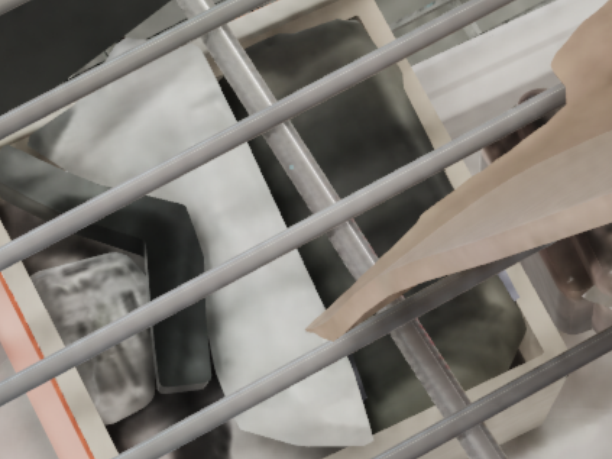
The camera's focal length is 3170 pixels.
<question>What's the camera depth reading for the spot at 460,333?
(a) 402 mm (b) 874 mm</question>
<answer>(b) 874 mm</answer>
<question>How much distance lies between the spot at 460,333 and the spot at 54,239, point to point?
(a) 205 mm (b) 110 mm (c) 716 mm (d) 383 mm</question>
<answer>(d) 383 mm</answer>
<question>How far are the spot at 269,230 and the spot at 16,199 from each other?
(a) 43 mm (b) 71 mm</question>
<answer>(b) 71 mm</answer>
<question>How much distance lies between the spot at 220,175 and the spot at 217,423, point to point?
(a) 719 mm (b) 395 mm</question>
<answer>(b) 395 mm</answer>
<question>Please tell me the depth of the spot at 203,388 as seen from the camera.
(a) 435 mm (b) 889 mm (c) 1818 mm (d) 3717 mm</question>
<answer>(b) 889 mm</answer>
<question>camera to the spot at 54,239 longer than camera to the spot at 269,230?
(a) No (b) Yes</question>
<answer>(a) No</answer>
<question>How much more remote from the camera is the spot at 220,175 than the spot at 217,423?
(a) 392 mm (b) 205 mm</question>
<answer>(a) 392 mm</answer>
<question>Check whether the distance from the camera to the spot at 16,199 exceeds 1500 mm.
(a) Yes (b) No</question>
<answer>(b) No</answer>
